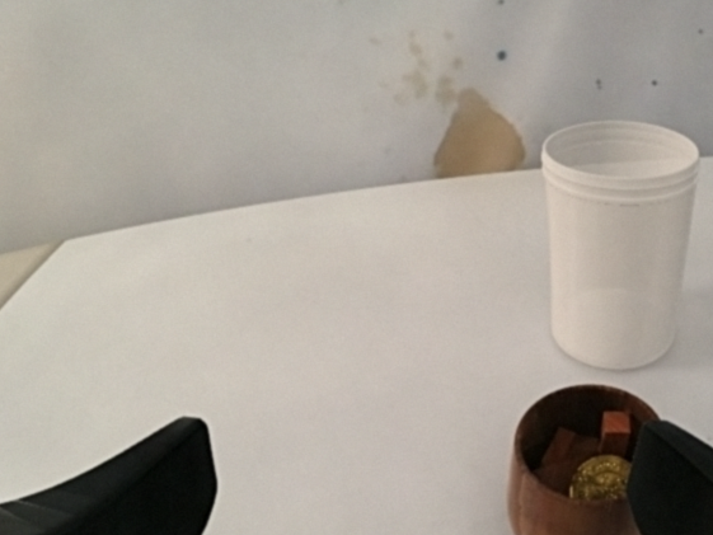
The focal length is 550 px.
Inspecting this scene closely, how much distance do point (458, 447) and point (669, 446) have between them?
0.232 m

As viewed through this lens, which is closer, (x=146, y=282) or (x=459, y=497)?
(x=459, y=497)

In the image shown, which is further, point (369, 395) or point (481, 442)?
point (369, 395)

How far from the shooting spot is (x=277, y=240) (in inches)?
23.79

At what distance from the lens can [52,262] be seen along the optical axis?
72.4cm

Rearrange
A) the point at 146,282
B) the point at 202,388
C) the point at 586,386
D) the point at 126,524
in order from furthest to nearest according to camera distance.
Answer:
1. the point at 146,282
2. the point at 202,388
3. the point at 586,386
4. the point at 126,524

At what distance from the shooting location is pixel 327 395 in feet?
1.251

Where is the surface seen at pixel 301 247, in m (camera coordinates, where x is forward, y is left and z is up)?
(0.579, 0.057, 0.021)

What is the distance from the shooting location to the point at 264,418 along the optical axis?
37.5cm

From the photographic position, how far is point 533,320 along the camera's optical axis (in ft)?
1.309

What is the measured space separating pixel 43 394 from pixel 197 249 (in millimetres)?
249

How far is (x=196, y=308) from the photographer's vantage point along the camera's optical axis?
522 mm

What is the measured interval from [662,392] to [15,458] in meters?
0.499

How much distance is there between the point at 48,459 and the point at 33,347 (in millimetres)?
197

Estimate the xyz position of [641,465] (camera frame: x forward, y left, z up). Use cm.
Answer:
(10.7, -6.4, -4.5)

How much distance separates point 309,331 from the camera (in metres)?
0.451

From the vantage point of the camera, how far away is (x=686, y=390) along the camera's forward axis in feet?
0.995

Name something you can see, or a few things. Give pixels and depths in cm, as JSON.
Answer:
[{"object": "plastic cup", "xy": [605, 294], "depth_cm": 30.6}]
